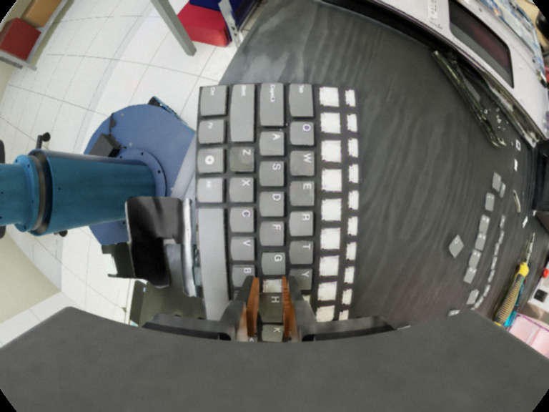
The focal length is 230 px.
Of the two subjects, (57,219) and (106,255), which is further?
(57,219)

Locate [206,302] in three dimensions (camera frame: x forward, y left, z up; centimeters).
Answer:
(14.6, 4.8, -6.8)

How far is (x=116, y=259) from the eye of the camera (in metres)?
0.147

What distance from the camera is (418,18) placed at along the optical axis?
4.52 inches

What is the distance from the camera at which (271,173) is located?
0.139m

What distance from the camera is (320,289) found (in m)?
0.146

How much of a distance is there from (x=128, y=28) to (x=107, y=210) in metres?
1.164

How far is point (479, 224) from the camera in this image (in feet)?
0.474

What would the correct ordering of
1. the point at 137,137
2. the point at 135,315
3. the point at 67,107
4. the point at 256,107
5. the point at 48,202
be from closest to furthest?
1. the point at 256,107
2. the point at 48,202
3. the point at 137,137
4. the point at 135,315
5. the point at 67,107

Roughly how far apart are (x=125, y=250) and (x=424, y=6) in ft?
1.064

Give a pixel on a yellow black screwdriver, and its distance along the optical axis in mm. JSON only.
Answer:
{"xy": [507, 296], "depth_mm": 143}

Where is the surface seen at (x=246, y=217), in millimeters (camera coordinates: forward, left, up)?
(141, 18, -7)

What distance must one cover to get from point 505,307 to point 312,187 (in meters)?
0.264

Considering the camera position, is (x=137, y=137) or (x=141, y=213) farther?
(x=137, y=137)

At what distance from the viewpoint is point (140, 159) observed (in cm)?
60.2

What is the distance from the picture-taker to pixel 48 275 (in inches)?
36.24

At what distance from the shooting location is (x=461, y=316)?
43 mm

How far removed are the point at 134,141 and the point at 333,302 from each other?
0.721m
